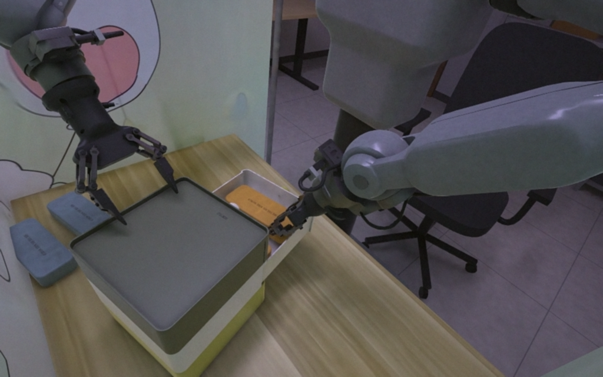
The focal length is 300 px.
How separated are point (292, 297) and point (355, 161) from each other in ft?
1.171

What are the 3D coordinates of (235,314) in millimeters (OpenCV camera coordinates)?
(-111, 211, 507)

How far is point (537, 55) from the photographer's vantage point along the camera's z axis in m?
1.228

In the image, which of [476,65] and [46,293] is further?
[476,65]

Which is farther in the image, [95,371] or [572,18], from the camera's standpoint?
[95,371]

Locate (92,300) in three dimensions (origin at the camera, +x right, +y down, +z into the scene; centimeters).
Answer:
(-38.9, 20.8, 56.7)

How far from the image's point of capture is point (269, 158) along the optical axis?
133.3cm

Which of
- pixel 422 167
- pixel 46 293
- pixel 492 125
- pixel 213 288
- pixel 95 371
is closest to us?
pixel 492 125

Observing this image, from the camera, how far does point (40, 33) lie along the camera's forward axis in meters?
0.345

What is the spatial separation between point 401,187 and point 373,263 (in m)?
0.389

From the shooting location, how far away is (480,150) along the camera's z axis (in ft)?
0.926

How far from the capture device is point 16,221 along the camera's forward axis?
2.203 feet

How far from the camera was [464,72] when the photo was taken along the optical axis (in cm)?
141.0

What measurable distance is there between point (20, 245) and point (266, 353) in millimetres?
521

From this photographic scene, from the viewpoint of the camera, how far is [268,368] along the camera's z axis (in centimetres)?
52.0

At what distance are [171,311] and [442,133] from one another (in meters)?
0.371

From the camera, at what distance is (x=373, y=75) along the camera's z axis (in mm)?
599
